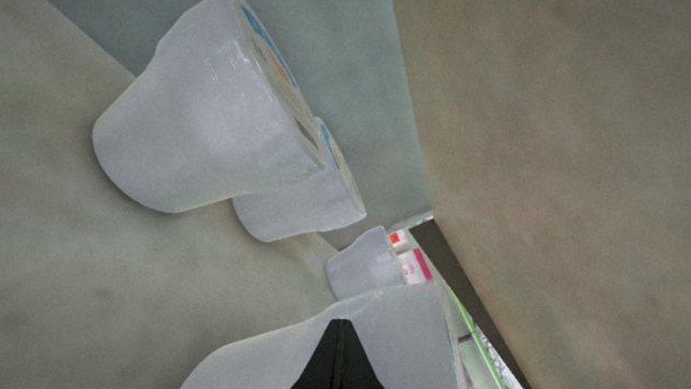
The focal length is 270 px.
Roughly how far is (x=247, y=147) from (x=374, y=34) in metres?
0.239

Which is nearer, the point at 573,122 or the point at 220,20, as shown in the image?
the point at 573,122

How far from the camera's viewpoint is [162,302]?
0.182m

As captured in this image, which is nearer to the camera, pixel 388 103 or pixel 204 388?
pixel 204 388

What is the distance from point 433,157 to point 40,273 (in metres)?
0.408

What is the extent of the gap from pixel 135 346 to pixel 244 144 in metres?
0.134

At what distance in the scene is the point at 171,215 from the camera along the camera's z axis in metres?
0.223

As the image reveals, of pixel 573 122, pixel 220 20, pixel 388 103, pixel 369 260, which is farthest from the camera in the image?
pixel 369 260

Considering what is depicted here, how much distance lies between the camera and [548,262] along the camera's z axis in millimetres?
207

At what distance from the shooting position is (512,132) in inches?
6.84

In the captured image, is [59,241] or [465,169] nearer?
[59,241]

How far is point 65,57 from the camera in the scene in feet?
0.638

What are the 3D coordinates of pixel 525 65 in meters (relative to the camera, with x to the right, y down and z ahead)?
(0.090, -0.065, 0.135)

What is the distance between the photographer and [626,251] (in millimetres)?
128

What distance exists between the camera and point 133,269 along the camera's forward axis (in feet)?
0.567

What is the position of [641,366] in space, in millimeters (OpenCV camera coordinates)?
(171, 99, 156)

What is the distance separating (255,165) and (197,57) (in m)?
0.066

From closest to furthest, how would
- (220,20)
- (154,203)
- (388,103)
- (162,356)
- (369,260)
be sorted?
(220,20), (162,356), (154,203), (388,103), (369,260)

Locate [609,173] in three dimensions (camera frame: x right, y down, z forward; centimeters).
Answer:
(11.4, -0.9, 11.7)

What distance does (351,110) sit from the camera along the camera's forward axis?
386mm

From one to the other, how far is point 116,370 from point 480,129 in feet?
0.928

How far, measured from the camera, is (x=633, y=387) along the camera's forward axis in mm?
174

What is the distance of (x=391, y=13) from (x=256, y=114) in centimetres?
24.0
